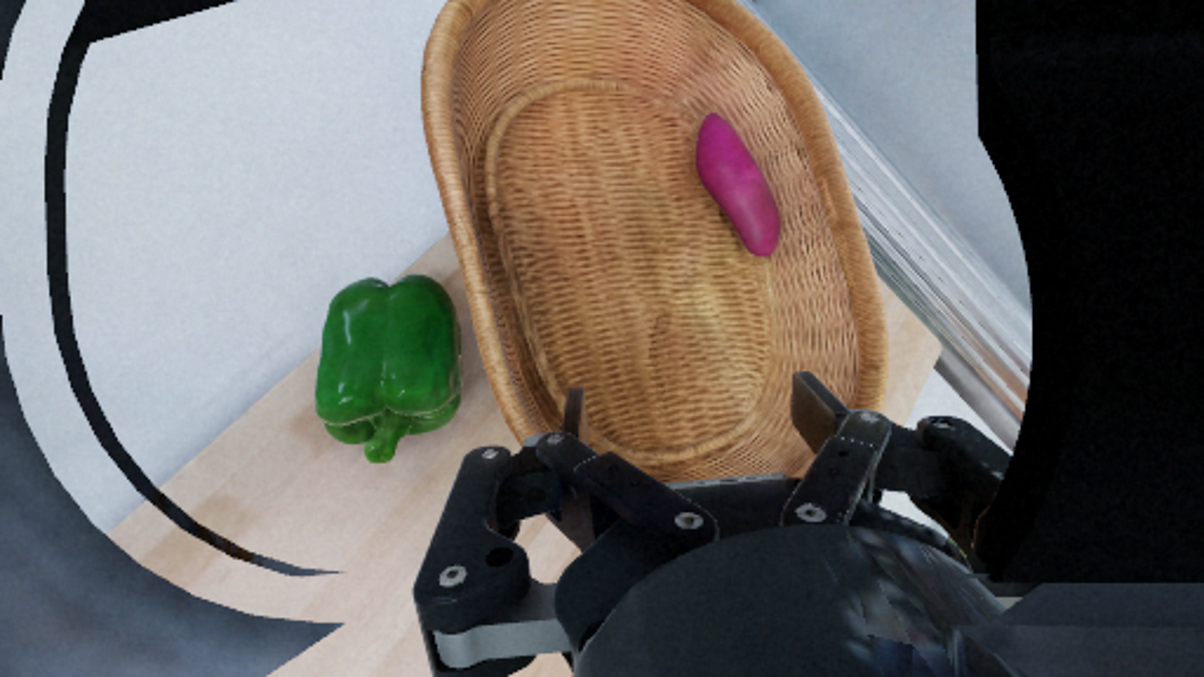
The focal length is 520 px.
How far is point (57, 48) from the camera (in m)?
0.29
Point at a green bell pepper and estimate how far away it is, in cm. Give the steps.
Position in the image: (365, 334)
Edge pixels: (389, 285), (389, 460)
Size in pixels = 460 - 285 = 175 px
True size ≈ 8.6 cm
Distance from the camera = focal length · true size / size in pixels = 520 · 8.6 / 175 = 25.6 cm
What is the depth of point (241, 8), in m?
0.33
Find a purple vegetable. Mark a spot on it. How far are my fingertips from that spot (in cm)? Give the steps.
Where the fingertips would meet: pixel (685, 393), depth ≈ 21.2 cm
Purple vegetable: pixel (758, 224), depth ≈ 36.4 cm
Forward = object depth - fingertip depth = 36.4 - 21.2 = 15.2 cm
Right of the fingertips ≈ 7.6 cm
Down from the fingertips ≈ -10.2 cm
Distance = √(forward² + right² + down²) = √(15.2² + 7.6² + (-10.2)²) = 19.8 cm
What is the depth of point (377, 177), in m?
0.33
